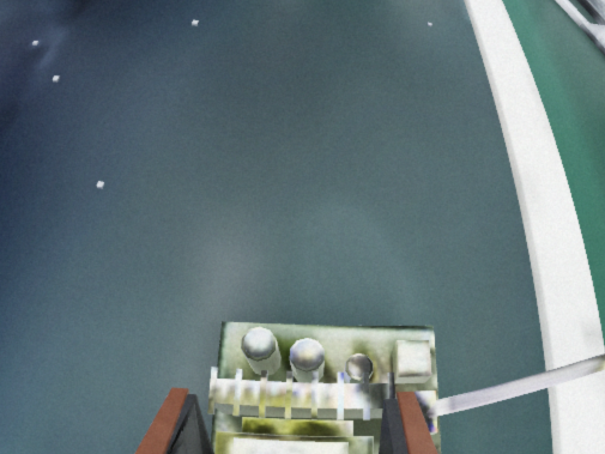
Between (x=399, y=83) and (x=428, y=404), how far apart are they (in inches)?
9.06

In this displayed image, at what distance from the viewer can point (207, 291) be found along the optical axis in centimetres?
20.8

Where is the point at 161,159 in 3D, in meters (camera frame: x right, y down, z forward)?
(-0.075, -0.035, 0.239)

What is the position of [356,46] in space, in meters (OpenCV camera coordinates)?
(0.038, -0.128, 0.315)

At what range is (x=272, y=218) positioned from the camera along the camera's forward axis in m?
0.233

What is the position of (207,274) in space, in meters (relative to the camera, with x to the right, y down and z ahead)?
(-0.043, 0.022, 0.212)

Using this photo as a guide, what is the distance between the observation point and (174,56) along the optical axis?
0.917 feet

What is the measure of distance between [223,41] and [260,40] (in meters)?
0.025

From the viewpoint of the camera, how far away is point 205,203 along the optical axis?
0.758 feet

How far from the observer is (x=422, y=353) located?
135mm

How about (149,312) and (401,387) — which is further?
(149,312)

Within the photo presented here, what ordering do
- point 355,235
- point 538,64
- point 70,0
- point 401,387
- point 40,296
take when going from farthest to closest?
point 538,64
point 70,0
point 355,235
point 40,296
point 401,387

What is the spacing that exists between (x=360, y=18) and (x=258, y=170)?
0.559 feet

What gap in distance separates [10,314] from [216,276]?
0.099m

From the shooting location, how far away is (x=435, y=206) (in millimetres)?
255

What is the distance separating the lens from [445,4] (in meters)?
0.373

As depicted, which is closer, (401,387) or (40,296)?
(401,387)

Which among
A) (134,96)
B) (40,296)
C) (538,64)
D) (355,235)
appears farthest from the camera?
(538,64)

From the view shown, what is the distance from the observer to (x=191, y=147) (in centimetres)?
24.6

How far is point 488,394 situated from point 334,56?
24.6 centimetres

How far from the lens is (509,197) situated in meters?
0.269

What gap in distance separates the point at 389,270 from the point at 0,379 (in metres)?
0.190

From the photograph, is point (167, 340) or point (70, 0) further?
point (70, 0)
